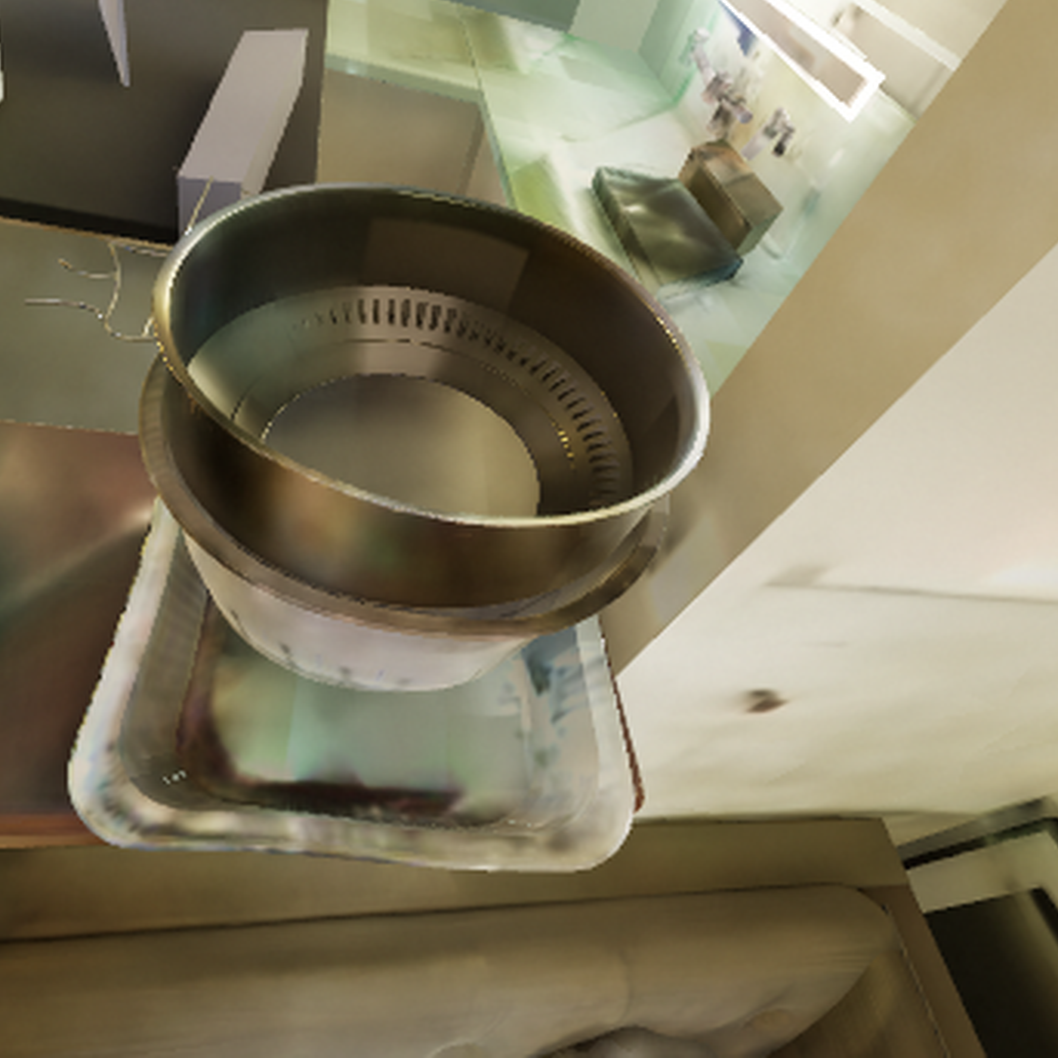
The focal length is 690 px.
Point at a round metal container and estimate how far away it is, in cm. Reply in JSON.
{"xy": [343, 316], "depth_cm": 39.9}
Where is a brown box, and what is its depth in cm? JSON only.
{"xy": [744, 217], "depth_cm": 125.7}
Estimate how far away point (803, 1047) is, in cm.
74.1
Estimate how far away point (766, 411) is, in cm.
34.3
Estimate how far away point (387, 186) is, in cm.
36.4
